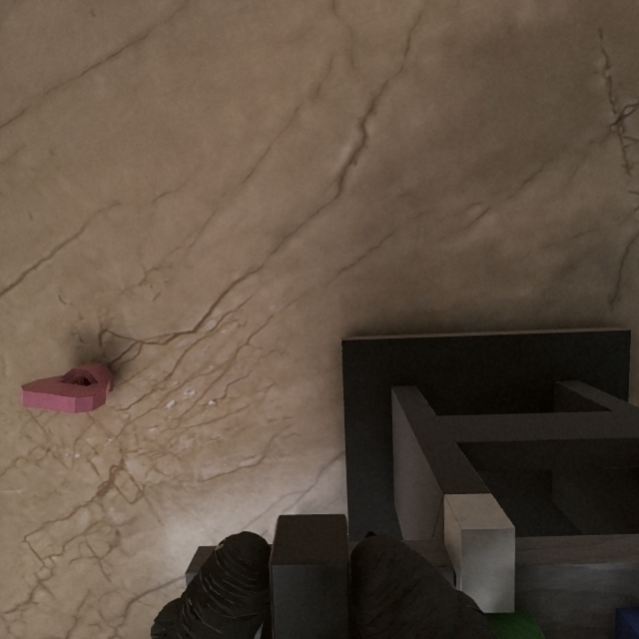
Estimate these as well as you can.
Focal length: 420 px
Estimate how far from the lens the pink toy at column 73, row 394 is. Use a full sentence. The pink toy at column 73, row 394 has a depth from the camera of 0.225m.
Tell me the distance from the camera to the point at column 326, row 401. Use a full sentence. Judging by eye, the point at column 326, row 401 is 0.263m from the camera.
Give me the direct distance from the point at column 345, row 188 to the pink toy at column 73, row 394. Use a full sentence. Taking depth into account, the point at column 345, row 188 and the pink toy at column 73, row 394 are 0.189m apart.
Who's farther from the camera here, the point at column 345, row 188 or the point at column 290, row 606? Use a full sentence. Comparing the point at column 345, row 188 with the point at column 290, row 606, the object at greater depth is the point at column 345, row 188.
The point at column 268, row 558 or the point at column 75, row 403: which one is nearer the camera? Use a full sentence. Between the point at column 268, row 558 and the point at column 75, row 403, the one more in the foreground is the point at column 268, row 558.
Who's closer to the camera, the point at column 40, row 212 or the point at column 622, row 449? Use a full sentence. In the depth comparison of the point at column 40, row 212 and the point at column 622, row 449, the closer one is the point at column 622, row 449.
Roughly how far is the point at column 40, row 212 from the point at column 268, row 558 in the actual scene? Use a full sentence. Measured in 3D, the distance from the point at column 40, row 212 to the point at column 268, row 558 is 0.254m.
